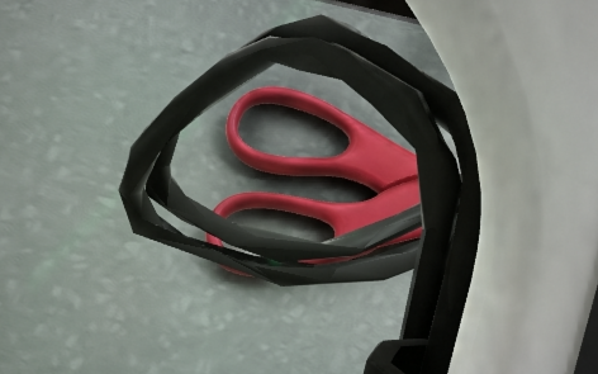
The red scissors seen at 390,165 lies at roughly 101 cm from the camera.
Point 271,308 appears at a camera distance of 100 cm.
Of the two, point 596,204 and point 316,315, the one nearest the camera is point 596,204.
Measured from the camera, point 324,109 is 102 cm away.
Seen from the camera, point 94,169 lies at a depth of 103 cm.
Between point 131,207 and point 63,20, the nearer to the camera turns out to be point 131,207.
